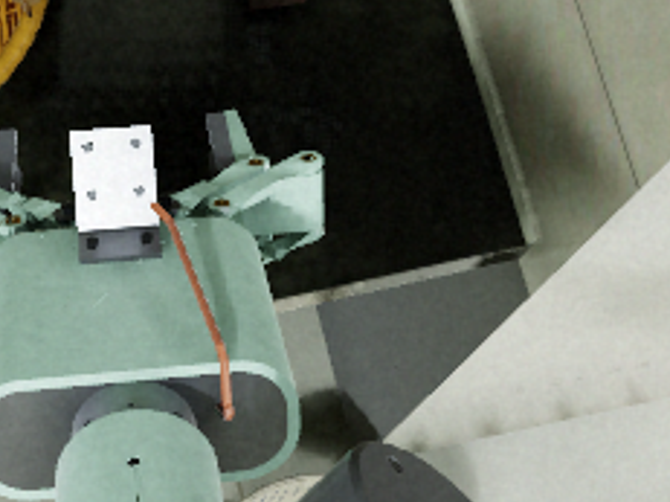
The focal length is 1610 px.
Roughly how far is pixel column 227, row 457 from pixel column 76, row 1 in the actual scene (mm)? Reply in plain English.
Pixel column 227, row 457 and pixel column 76, row 1 are 413 mm apart.
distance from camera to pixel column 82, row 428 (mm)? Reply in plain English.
Pixel column 82, row 428 sits 465 mm from the camera.
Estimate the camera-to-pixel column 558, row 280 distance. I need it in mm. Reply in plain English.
Pixel column 558, row 280 lies at roughly 834 mm from the camera.
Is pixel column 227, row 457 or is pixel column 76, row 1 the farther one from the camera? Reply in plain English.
As for pixel column 227, row 457 and pixel column 76, row 1, the farther away is pixel column 76, row 1.
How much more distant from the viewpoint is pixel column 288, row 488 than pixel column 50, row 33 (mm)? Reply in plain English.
Subtracting the depth of pixel column 50, row 33 from that of pixel column 288, row 488 gives 475 mm.
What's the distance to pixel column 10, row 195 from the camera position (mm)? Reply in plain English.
The z-distance from the camera to pixel column 10, row 195 is 578 mm.
